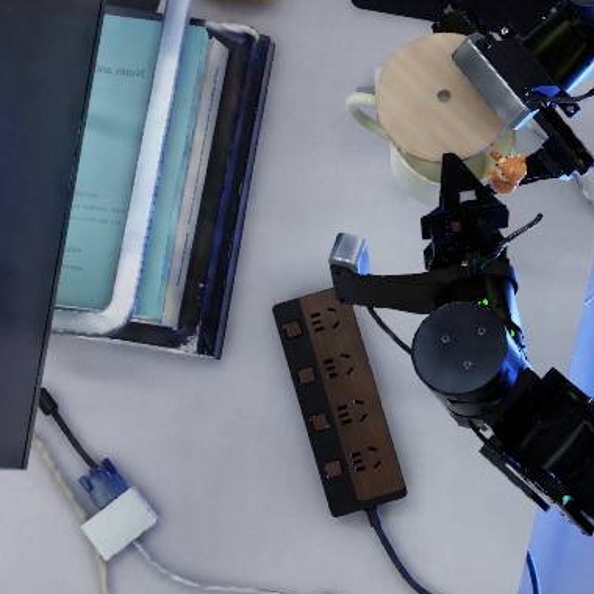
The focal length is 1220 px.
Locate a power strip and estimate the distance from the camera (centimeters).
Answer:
(335, 436), 104.1 centimeters

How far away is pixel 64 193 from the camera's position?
916 millimetres

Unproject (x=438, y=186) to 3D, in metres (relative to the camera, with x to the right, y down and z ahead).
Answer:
(0.106, -0.083, 0.920)

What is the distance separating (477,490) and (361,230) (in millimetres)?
252

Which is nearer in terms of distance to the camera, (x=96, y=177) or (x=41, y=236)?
(x=41, y=236)

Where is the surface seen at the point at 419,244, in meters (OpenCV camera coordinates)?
(0.109, -0.047, 1.090)

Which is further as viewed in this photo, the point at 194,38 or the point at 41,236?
the point at 194,38

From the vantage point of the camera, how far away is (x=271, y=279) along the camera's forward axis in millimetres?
1095

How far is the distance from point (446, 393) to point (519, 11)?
0.493m

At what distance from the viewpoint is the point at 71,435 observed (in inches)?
42.50

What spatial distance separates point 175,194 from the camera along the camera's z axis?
1.020 meters

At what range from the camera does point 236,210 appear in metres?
1.080

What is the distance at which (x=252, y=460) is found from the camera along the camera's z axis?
107.3cm

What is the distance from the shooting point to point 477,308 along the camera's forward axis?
762 millimetres

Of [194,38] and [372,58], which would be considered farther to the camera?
[372,58]

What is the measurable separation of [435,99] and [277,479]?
0.362 m

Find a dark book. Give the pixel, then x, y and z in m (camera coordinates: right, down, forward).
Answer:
(193, 310), at (-0.089, 0.012, 1.049)

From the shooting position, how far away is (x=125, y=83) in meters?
1.034

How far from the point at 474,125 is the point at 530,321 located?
0.231 meters
